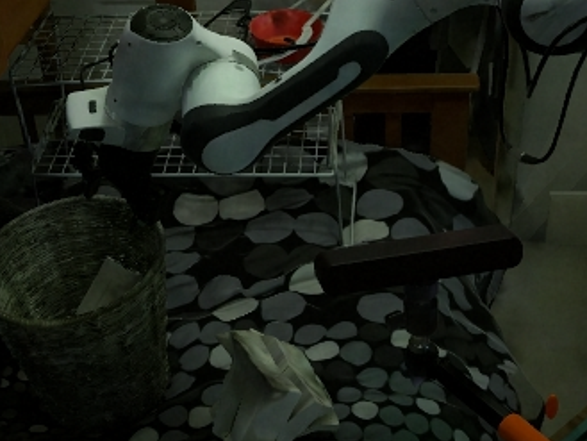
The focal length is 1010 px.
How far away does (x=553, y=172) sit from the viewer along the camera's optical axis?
10.066 ft

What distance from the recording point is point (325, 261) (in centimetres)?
84.1

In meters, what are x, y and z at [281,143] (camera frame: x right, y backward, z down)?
(-0.026, -2.043, -0.155)

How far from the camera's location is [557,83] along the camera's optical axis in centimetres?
290.9

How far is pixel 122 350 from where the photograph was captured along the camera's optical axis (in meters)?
1.406

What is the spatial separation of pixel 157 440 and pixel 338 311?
0.394 m

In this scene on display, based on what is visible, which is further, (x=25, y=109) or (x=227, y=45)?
(x=25, y=109)

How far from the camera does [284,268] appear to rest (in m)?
1.813

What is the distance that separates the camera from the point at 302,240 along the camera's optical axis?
1857mm

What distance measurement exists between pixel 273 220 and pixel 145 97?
74.8 centimetres

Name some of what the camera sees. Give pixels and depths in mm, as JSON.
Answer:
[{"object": "white cloth", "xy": [266, 388], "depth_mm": 1306}, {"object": "woven wicker basket", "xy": [34, 345], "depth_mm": 1360}]

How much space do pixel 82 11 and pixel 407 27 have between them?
196.1 cm

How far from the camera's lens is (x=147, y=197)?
1.317m

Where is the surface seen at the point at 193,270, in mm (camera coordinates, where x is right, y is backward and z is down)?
(-178, -1786, 89)

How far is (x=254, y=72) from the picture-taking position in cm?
120.5

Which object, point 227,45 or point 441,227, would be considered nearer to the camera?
point 227,45

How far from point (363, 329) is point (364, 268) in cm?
82.7

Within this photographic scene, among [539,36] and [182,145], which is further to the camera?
[182,145]
